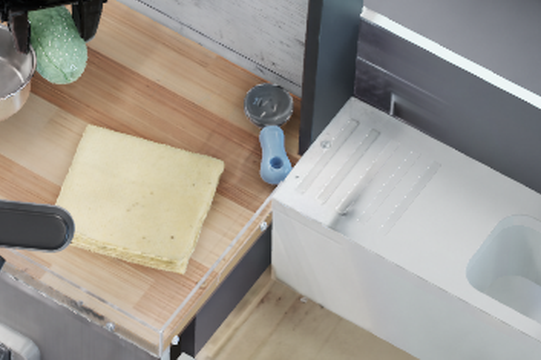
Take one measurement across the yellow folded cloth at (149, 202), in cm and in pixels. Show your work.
Physical size ≈ 10.7 cm
Edge pixels: (64, 180), (205, 218)
Size in the image = √((205 − 64)² + (218 − 180)²) = 146 px
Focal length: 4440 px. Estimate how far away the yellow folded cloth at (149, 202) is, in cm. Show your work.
Depth = focal length × physical size ÷ size in the image = 4440 × 10.7 ÷ 146 = 325.4 cm
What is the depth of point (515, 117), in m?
3.139
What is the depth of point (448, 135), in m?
3.204
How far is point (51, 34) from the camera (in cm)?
322.7
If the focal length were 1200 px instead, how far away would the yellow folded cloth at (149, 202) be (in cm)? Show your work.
Depth = focal length × physical size ÷ size in the image = 1200 × 10.7 ÷ 146 = 87.9 cm
